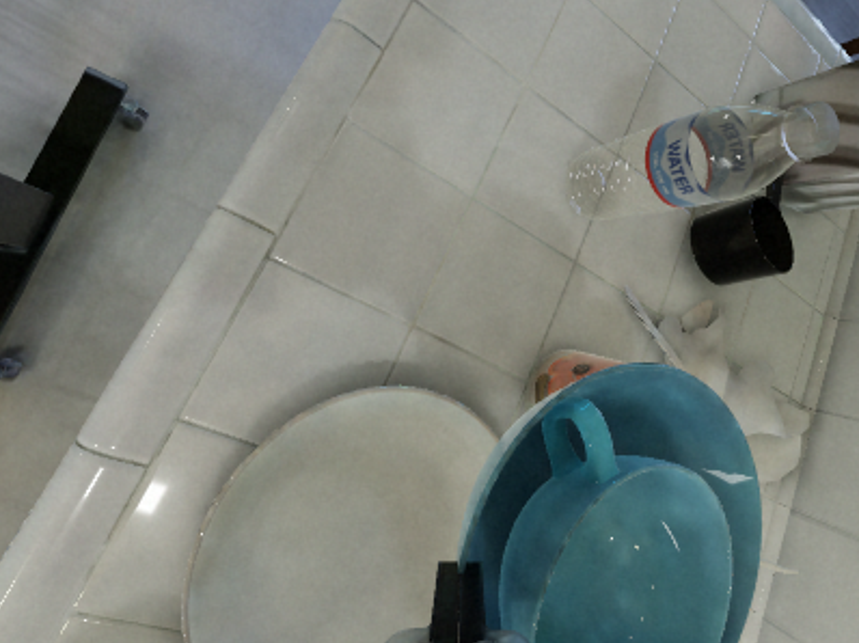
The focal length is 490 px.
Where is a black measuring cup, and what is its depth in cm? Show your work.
Location: (721, 236)
Edge pixels: (690, 242), (785, 223)
Size in pixels = √((785 − 690)² + (242 − 223)²) = 97 px
Physical size ≈ 9.3 cm
Depth = focal length × physical size ÷ size in pixels = 490 × 9.3 ÷ 97 = 47.0 cm
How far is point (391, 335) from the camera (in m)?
0.355
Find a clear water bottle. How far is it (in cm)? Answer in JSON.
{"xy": [743, 149], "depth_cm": 28.2}
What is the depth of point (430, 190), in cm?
37.3
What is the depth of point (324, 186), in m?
0.339
